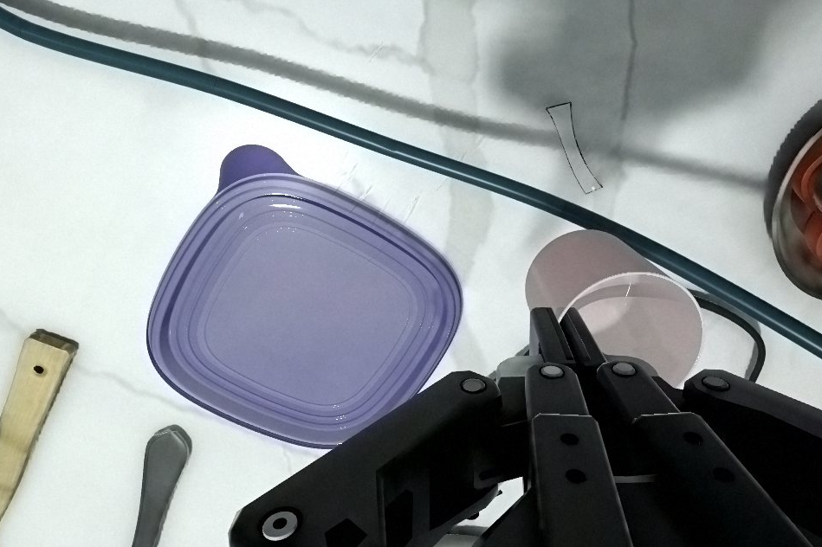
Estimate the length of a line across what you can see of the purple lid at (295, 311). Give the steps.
Real size ≈ 16.8 cm
Opposite edges: (178, 245), (424, 385)
Apparent size = √((424 − 178)² + (385 − 245)²) = 283 px
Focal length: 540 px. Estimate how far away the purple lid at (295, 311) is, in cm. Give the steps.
Depth = focal length × real size / apparent size = 540 × 16.8 / 283 = 32.1 cm
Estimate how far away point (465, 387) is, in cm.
11.0
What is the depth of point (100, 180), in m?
0.292
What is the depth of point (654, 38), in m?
0.297
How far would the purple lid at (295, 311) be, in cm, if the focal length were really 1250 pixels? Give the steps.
Depth = focal length × real size / apparent size = 1250 × 16.8 / 283 = 74.2 cm
